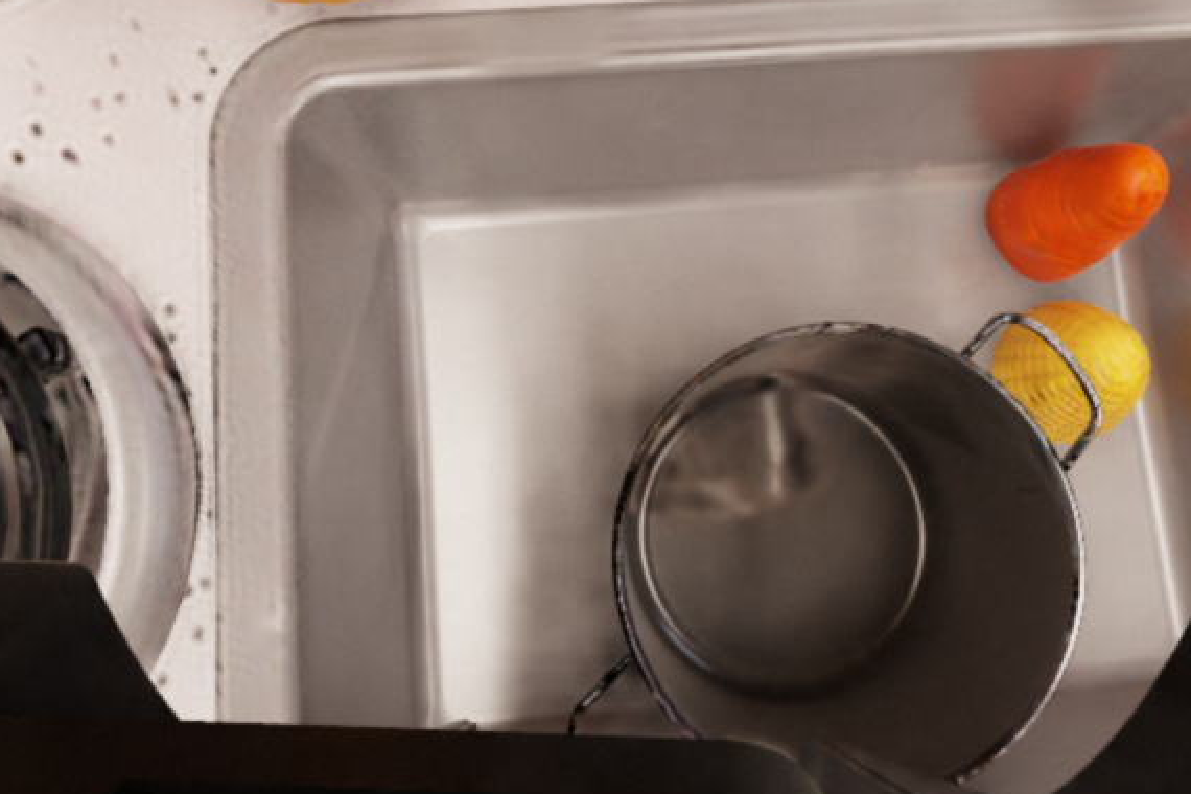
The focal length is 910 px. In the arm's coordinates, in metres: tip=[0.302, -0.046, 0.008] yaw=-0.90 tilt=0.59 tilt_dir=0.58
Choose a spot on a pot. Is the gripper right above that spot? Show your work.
Pot: pixel (903, 602)
Going straight down, the gripper lands at: (621, 644)
Offset right in the picture ≈ 0.074 m
Offset up in the picture ≈ 0.013 m
Picture right, in the arm's axes = (cos(yaw), sin(yaw)) = (cos(-0.90), sin(-0.90)) = (0.622, -0.783)
Picture up, in the arm's axes = (-sin(yaw), cos(yaw)) = (0.783, 0.622)
Move = offset right × picture right + offset up × picture up = 0.074 × (0.622, -0.783) + 0.013 × (0.783, 0.622) = (0.056, -0.050) m
Target = tip + move = (0.302, -0.046) + (0.056, -0.050) = (0.358, -0.096) m
Distance to move = √(0.056² + (-0.050)²) = 0.075 m
Lined up (within 0.02 m)? 0.075 ≥ 0.02, so no
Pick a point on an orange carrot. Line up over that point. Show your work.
Orange carrot: pixel (1033, 235)
Going straight down, the gripper lands at: (621, 644)
Offset right in the picture ≈ 0.102 m
Offset up in the picture ≈ 0.107 m
Picture right, in the arm's axes = (cos(yaw), sin(yaw)) = (cos(-0.90), sin(-0.90)) = (0.622, -0.783)
Picture up, in the arm's axes = (-sin(yaw), cos(yaw)) = (0.783, 0.622)
Move = offset right × picture right + offset up × picture up = 0.102 × (0.622, -0.783) + 0.107 × (0.783, 0.622) = (0.147, -0.013) m
Target = tip + move = (0.302, -0.046) + (0.147, -0.013) = (0.449, -0.059) m
Distance to move = √(0.147² + (-0.013)²) = 0.148 m
Lined up before the move (within 0.02 m)? 0.148 ≥ 0.02, so no
